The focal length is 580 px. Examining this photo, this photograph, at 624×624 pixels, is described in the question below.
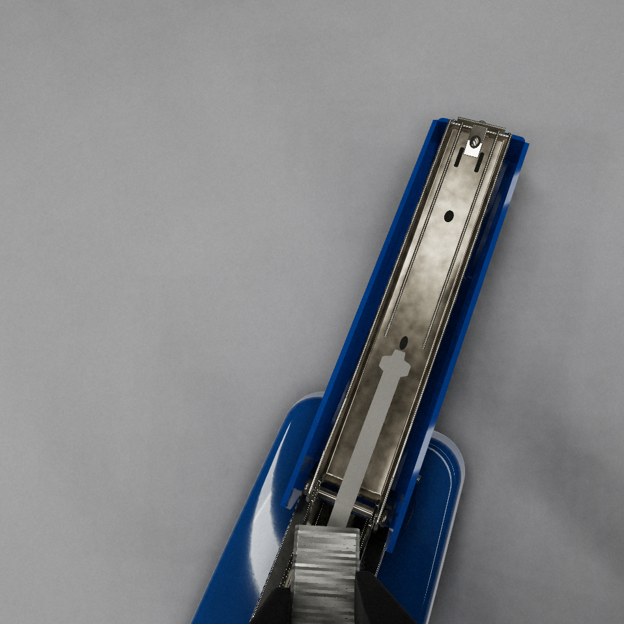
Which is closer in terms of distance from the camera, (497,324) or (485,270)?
(485,270)

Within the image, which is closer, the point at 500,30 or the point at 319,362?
the point at 319,362

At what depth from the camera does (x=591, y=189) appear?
175 mm

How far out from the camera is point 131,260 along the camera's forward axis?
189 millimetres

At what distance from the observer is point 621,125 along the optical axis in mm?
180

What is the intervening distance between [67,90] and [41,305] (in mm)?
83

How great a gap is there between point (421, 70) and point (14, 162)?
147 mm

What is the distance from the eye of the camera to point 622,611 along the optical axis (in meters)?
0.14

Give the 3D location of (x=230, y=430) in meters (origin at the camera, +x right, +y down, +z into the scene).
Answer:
(-0.024, 0.035, 0.168)

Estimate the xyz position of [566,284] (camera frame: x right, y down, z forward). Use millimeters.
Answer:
(74, -8, 167)

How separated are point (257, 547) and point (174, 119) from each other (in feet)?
0.47

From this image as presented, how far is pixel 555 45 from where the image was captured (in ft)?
0.63

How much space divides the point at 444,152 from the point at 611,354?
0.238 feet

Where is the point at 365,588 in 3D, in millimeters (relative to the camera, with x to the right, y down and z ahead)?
(9, 44, 91)

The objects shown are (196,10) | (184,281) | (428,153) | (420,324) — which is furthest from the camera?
(196,10)

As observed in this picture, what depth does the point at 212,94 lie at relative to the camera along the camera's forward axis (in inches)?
8.02

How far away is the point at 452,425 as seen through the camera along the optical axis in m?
0.16

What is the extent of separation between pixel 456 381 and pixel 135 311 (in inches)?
3.99

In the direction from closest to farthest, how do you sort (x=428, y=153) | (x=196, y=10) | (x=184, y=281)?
(x=428, y=153) < (x=184, y=281) < (x=196, y=10)

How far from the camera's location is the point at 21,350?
18.4 centimetres

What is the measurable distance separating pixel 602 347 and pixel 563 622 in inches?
2.83

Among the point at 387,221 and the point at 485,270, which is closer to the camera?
the point at 485,270

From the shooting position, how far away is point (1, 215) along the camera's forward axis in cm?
20.0
